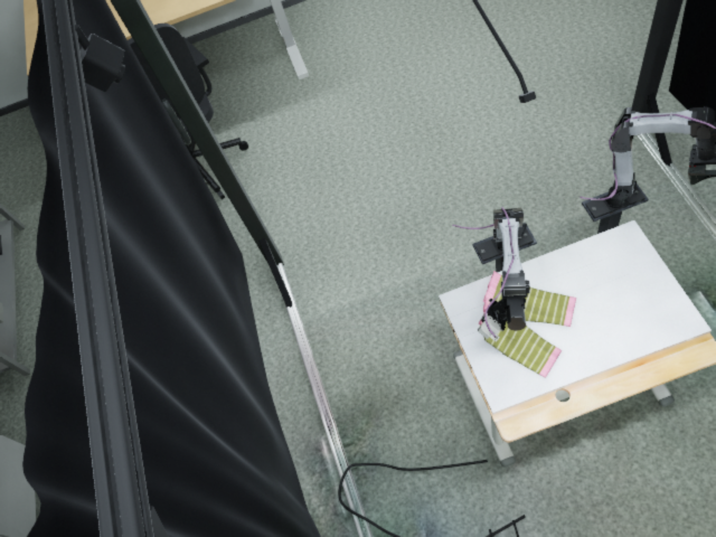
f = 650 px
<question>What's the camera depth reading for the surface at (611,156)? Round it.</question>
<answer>3.4 meters</answer>
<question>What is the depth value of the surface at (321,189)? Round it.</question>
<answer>3.6 meters</answer>
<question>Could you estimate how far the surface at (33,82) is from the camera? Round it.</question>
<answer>1.2 meters</answer>
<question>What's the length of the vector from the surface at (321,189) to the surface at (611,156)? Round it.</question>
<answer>1.6 meters</answer>
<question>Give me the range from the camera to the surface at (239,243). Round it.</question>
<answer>3.5 meters</answer>
